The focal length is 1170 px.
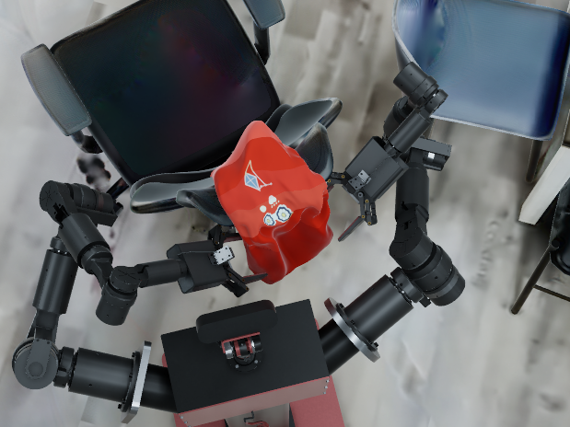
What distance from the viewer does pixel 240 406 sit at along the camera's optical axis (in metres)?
2.443

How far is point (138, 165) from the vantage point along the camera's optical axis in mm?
3080

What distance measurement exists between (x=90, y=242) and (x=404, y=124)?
675 millimetres

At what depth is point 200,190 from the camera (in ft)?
7.975

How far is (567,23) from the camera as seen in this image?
3.255 metres

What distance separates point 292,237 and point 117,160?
743 mm

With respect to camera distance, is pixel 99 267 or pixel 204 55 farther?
pixel 204 55

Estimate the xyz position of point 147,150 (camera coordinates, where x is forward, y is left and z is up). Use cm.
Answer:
(309.4, 36.4, 16.7)

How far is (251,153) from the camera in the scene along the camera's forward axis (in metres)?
2.400

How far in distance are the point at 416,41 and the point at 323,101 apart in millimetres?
538

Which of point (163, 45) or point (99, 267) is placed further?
point (163, 45)

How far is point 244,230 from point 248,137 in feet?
0.655

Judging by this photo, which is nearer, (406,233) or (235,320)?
(235,320)

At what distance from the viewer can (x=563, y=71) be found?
319.8cm

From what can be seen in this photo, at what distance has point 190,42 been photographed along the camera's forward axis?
3.185 metres

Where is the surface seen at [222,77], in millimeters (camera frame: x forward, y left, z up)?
(3155, 169, 367)

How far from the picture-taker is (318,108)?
274.5cm

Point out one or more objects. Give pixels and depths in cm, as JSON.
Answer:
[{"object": "red printed shirt", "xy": [280, 210], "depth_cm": 237.5}]
